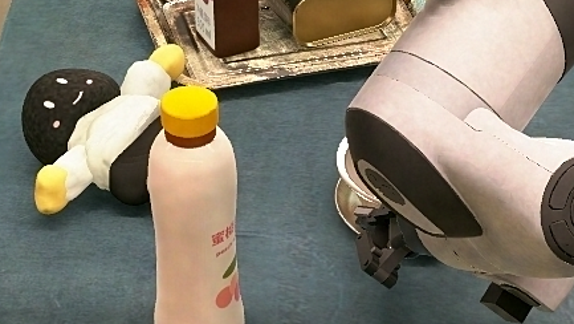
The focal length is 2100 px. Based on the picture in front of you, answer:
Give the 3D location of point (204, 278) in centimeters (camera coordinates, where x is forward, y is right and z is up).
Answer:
(144.7, -5.7, -8.0)

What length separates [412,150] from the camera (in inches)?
49.01

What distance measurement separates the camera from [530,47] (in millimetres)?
1264

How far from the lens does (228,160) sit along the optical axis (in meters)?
1.41

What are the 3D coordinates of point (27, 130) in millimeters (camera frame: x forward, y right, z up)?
(1653, -203, 24)

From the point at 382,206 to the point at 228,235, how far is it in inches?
4.92

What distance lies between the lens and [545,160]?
123.8cm

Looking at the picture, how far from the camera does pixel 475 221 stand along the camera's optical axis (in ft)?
4.16

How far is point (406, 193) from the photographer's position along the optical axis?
1.26m

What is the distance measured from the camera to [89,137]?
1.63 metres

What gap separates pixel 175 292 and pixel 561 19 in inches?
13.97

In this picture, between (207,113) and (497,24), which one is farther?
(207,113)

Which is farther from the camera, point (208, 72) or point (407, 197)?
point (208, 72)

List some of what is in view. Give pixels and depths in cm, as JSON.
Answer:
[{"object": "white bottle", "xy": [204, 211], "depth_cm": 141.2}]

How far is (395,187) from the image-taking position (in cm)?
126.6

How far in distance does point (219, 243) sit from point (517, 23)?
29.0 centimetres

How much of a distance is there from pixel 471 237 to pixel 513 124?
0.07 meters

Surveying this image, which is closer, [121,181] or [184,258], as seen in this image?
[184,258]
